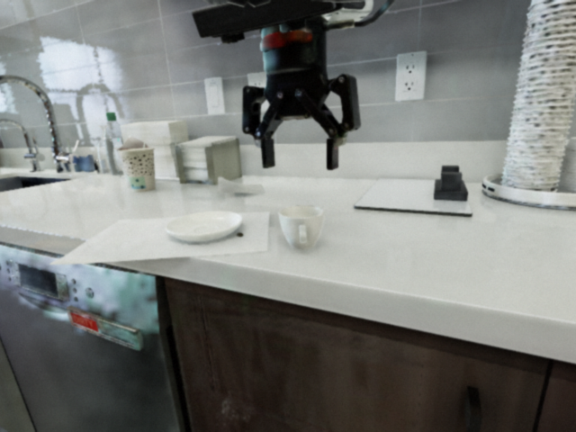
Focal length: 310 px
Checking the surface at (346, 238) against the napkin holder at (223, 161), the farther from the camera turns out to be the napkin holder at (223, 161).
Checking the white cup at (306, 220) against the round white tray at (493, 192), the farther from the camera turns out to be the round white tray.
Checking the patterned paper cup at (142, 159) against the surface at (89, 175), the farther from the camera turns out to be the surface at (89, 175).
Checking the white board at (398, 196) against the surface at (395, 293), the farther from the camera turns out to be the white board at (398, 196).
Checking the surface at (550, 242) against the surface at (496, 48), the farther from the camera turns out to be the surface at (496, 48).
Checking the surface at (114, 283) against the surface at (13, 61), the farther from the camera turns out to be the surface at (13, 61).
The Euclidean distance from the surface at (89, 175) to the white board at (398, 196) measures 119.4 centimetres.
